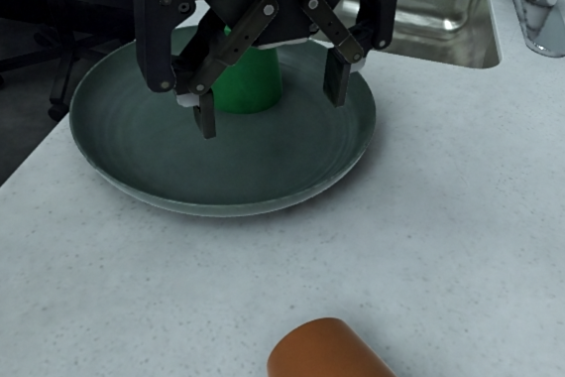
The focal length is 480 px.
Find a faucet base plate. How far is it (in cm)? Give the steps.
Pixel: (534, 19)
Endpoints: (518, 20), (558, 8)
Span in the image = sqrt((558 - 518)^2 + (20 - 8)^2) = 42 px
Real span: about 6.1 cm
Depth = focal length * real span / span in the image = 480 * 6.1 / 42 = 69.7 cm
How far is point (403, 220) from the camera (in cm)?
38.4
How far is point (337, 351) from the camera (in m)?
0.24
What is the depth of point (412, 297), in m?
0.34
